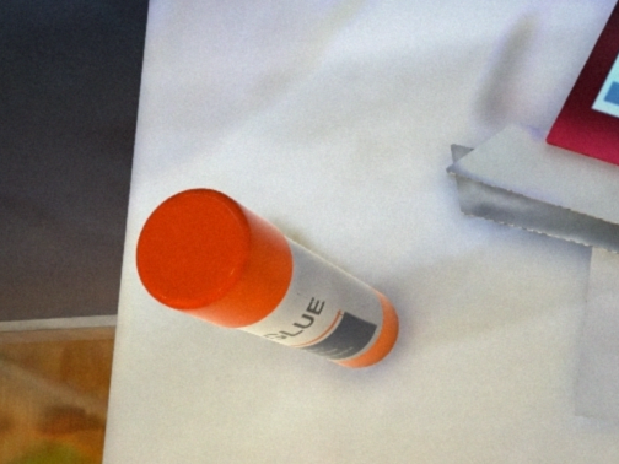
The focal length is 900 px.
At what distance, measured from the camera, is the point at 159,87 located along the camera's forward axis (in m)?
0.34

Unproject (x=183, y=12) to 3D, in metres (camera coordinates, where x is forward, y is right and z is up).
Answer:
(0.351, -0.049, 0.085)

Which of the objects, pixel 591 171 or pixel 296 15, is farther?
pixel 296 15

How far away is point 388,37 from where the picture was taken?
12.30 inches

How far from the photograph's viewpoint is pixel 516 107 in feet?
0.94

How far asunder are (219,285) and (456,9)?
0.523 ft

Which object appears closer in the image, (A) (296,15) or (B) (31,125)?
(A) (296,15)

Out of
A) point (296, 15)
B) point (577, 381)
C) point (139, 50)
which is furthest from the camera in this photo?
point (139, 50)

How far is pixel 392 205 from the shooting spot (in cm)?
29.4

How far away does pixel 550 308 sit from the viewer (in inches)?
10.45

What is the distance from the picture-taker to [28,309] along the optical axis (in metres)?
1.10

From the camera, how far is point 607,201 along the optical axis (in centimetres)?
26.1

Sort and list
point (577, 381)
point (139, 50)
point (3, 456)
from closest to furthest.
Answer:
point (577, 381), point (139, 50), point (3, 456)

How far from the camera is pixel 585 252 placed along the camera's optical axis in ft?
0.87

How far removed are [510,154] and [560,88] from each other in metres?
0.03

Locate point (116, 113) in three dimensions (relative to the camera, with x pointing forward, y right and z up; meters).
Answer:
(0.532, -0.114, 0.070)

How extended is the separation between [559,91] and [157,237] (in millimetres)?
146

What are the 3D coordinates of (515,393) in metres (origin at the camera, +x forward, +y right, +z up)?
(0.263, 0.060, -0.047)

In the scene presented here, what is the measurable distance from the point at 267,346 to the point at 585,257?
0.10 meters

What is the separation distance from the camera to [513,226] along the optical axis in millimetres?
270

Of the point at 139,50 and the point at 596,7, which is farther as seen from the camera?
the point at 139,50

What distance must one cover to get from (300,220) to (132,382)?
0.268ft
